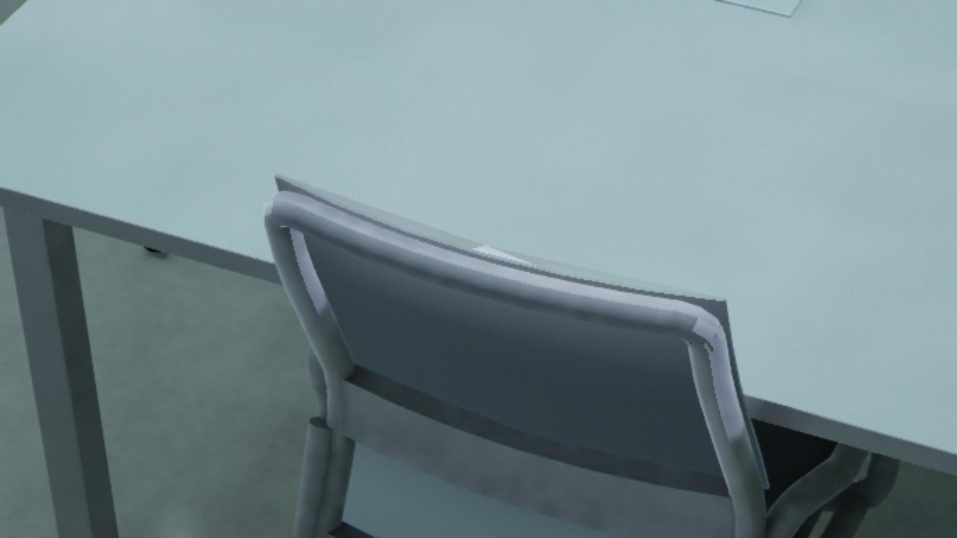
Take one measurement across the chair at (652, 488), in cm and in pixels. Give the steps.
Real size: about 61.7 cm
Edges: (299, 488), (892, 488)
Size in the image = 892 - 299 = 593 px
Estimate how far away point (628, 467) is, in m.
2.44
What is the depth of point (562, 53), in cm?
270.9
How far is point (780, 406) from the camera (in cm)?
230.2
